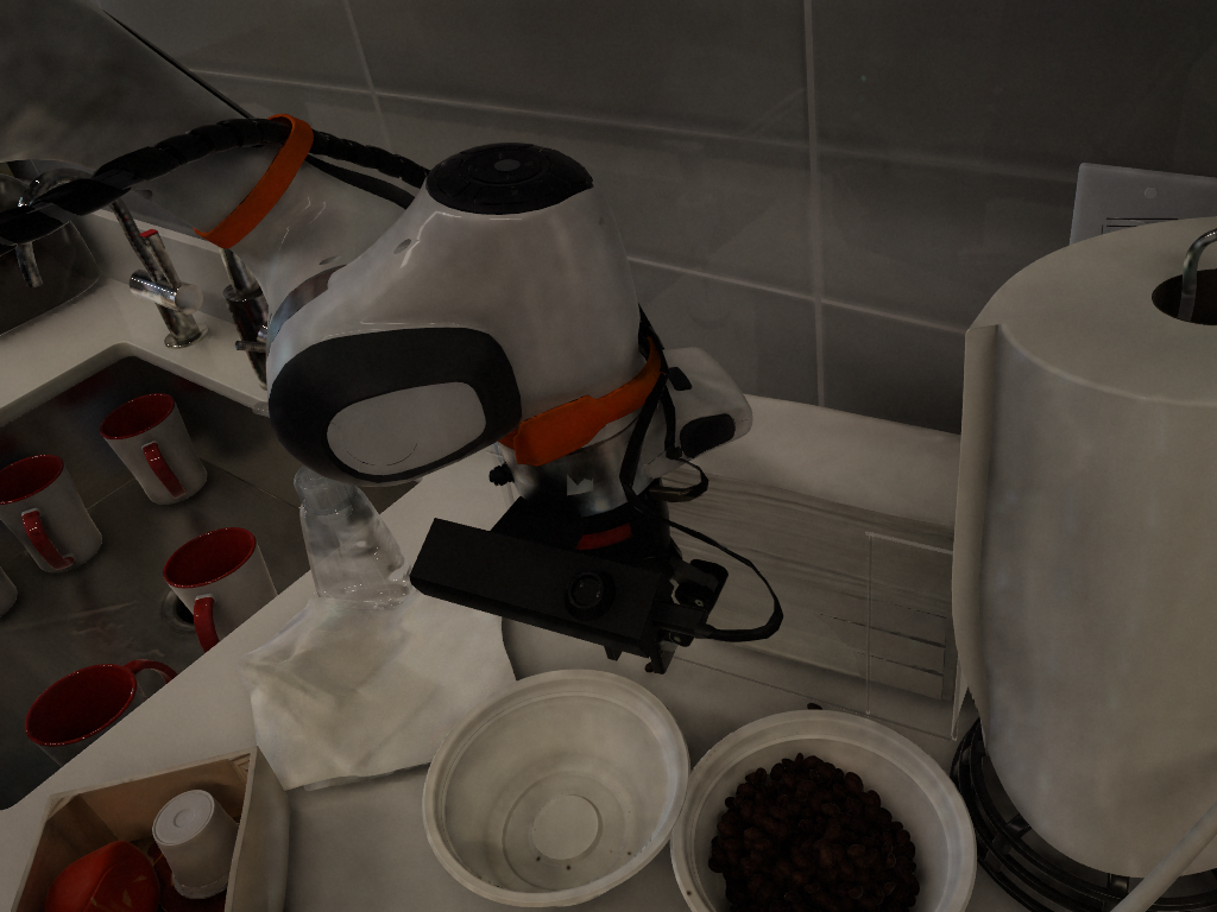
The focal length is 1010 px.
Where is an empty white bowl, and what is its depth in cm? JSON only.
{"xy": [529, 784], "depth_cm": 63.6}
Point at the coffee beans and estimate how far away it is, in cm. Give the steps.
Pixel: (806, 790)
Endpoints: (782, 762), (834, 795)
Size in pixels = √((834 - 782)² + (795 - 762)²) = 62 px
True size ≈ 3.4 cm
Distance = focal length · true size / size in pixels = 1010 · 3.4 / 62 = 55.4 cm
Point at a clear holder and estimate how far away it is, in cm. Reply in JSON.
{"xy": [918, 600], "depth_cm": 56.1}
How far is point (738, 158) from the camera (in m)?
0.631
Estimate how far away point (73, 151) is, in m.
0.437
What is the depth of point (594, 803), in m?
0.620
